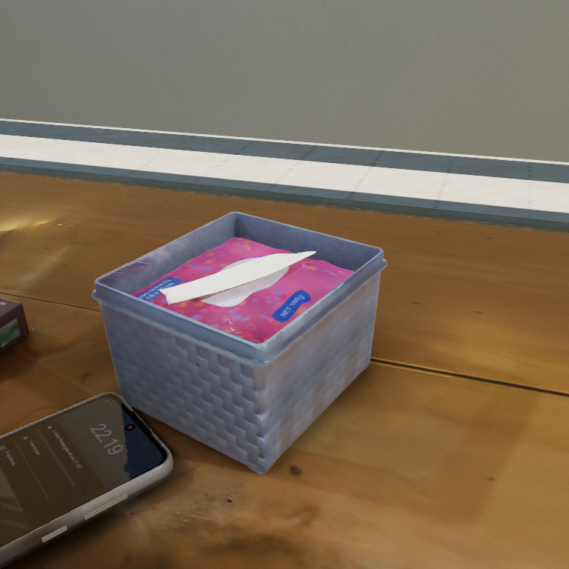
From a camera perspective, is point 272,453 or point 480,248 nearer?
point 272,453

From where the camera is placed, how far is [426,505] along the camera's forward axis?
31.9 centimetres

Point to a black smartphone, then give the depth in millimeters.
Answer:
[116, 448], 343 millimeters

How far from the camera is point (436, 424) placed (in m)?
0.373

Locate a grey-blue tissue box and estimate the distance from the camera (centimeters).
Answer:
[167,356], 34.1 centimeters

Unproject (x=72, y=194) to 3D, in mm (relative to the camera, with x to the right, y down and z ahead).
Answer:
(-252, -107, 739)

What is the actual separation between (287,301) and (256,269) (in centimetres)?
2.7

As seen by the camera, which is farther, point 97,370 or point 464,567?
point 97,370

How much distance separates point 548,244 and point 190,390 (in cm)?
40.7

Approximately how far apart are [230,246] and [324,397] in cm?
12.3

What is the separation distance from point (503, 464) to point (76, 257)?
0.418m

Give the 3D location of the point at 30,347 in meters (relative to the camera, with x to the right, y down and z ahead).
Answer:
(-0.185, 0.046, 0.452)

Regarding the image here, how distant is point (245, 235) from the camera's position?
0.448 meters

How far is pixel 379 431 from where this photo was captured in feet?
1.207

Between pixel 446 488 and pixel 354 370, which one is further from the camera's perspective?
pixel 354 370

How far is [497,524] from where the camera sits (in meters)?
0.307

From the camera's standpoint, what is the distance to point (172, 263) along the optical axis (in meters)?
0.405

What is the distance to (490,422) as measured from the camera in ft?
1.224

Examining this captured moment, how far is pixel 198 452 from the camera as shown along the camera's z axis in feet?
1.165
